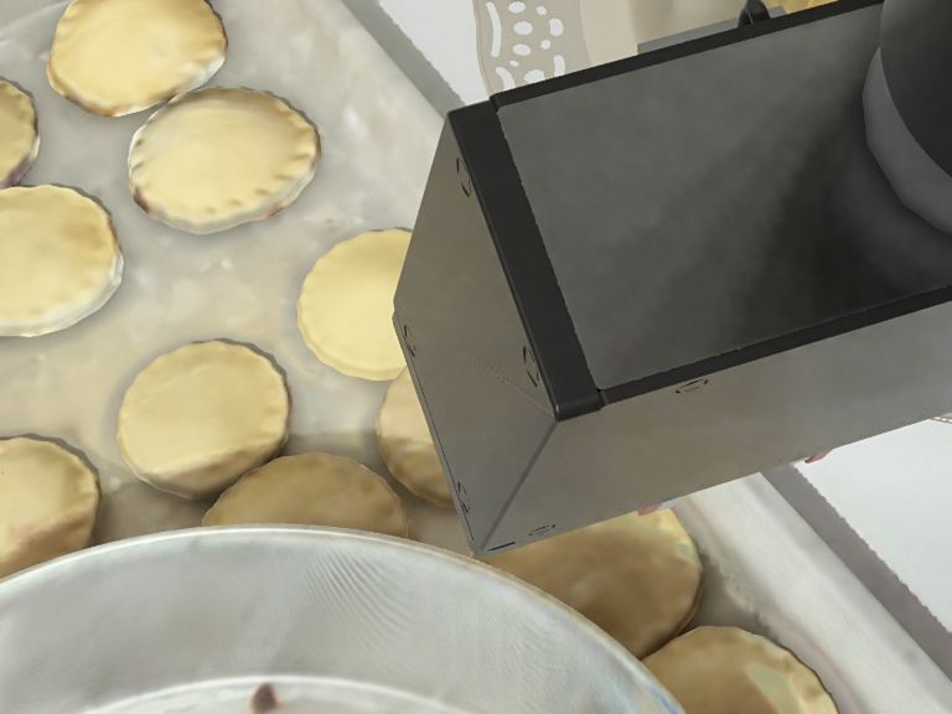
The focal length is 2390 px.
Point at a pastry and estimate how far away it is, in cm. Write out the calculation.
Position in the image: (239, 158)
Edges: (128, 180), (318, 133)
Span in the image = √((318 - 128)² + (180 - 133)²) = 196 px
Physical span ≈ 5.7 cm
Depth = focal length × physical span / span in the image = 2390 × 5.7 / 196 = 69.5 cm
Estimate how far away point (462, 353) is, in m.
0.342
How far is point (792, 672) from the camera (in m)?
0.580
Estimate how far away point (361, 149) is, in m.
0.702
